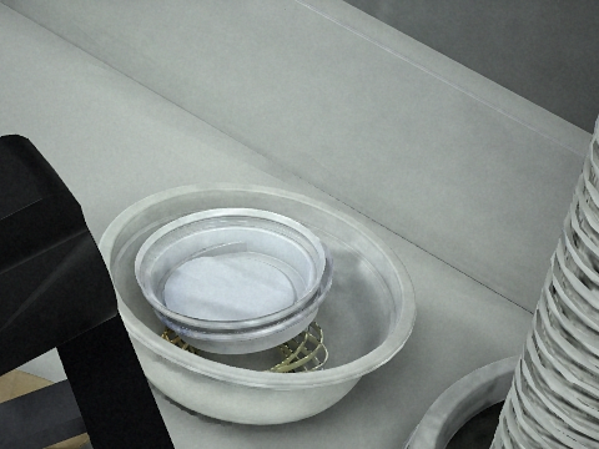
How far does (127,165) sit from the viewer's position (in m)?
1.240

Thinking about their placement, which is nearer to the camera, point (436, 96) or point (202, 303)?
point (202, 303)

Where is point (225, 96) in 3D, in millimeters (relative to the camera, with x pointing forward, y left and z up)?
(1271, 41, 71)

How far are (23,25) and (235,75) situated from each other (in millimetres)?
153

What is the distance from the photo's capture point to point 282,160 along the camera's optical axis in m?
1.263

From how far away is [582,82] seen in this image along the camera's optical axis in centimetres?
114.5

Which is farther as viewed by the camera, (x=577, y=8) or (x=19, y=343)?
(x=577, y=8)

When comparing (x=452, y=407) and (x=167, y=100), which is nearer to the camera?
(x=452, y=407)

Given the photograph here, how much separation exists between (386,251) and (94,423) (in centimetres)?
38.0

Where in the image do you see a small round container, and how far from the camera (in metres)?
[204,288], 1.105 metres

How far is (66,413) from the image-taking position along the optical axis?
0.772 m

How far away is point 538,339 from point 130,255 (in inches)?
10.20

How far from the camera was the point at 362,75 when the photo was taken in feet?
3.947

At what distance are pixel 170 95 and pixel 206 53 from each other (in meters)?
0.043

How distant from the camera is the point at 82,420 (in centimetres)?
77.1

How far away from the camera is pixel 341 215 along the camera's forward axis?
3.750 feet

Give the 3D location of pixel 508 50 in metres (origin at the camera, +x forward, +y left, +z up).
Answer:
(1.165, -0.107, 0.089)

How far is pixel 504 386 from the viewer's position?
43.41 inches
